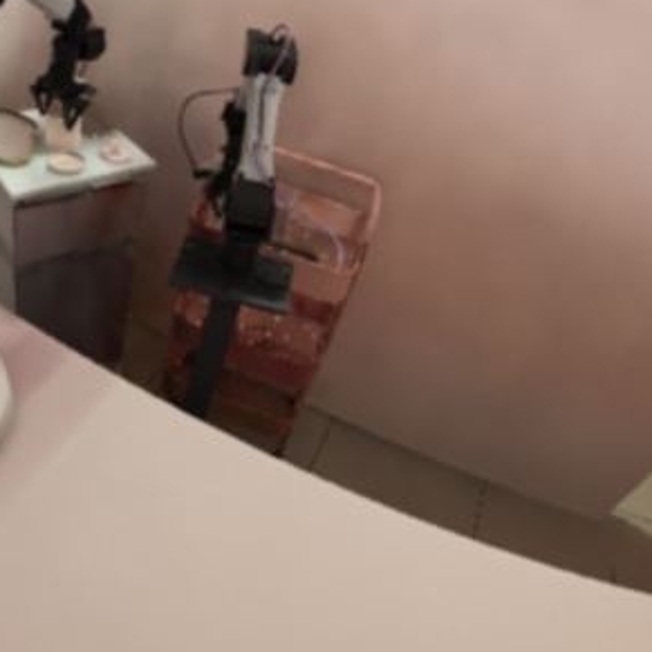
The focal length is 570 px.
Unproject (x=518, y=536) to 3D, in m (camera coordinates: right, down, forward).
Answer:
(0.680, 0.743, 1.853)

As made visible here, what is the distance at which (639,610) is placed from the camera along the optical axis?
2.876 feet

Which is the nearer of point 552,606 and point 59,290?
point 552,606

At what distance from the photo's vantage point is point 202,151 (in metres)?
1.535

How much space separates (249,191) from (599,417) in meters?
1.394

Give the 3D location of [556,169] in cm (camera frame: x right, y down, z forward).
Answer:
(57.8, -34.9, 130.1)

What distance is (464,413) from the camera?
6.033 feet

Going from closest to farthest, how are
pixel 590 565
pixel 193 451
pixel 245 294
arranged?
1. pixel 193 451
2. pixel 245 294
3. pixel 590 565

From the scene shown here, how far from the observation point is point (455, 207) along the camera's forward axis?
4.706 feet

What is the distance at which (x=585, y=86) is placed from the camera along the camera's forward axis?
1162 mm

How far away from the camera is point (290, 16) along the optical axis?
124.1 cm

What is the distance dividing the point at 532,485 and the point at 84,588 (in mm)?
1678

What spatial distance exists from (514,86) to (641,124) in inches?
13.14

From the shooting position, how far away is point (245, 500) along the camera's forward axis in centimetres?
84.6

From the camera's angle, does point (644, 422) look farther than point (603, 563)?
No

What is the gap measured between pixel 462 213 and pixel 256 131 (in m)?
0.714

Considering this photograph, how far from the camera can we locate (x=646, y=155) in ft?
3.985

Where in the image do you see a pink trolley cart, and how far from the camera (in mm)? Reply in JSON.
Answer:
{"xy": [310, 281], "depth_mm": 1294}
